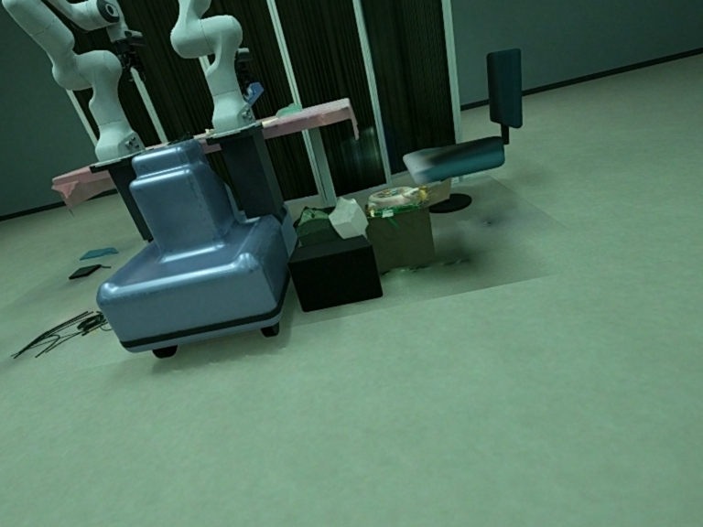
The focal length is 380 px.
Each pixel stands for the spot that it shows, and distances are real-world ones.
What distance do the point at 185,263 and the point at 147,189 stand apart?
0.290 m

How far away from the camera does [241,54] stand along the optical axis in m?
1.828

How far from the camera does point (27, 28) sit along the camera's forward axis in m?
1.244

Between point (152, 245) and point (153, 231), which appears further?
point (152, 245)

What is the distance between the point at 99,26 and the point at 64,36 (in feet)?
1.185

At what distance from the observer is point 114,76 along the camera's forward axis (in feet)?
4.746

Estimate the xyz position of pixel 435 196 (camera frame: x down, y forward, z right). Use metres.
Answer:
(-0.302, 1.693, 0.376)

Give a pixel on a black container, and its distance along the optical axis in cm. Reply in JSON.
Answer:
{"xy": [340, 249], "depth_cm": 151.7}

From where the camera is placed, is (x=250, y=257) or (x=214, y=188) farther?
(x=214, y=188)

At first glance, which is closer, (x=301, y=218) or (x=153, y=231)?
(x=153, y=231)

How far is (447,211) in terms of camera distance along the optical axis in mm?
2241

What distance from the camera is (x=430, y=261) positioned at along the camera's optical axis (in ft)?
5.746

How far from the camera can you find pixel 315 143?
2.013 m

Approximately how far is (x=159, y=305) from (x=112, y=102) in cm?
84.2

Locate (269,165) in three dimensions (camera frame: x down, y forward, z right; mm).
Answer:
(-423, 1622, -352)

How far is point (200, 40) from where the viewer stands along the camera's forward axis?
1.347m

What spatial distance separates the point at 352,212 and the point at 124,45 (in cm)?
126.7

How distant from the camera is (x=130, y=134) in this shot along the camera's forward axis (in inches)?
60.58
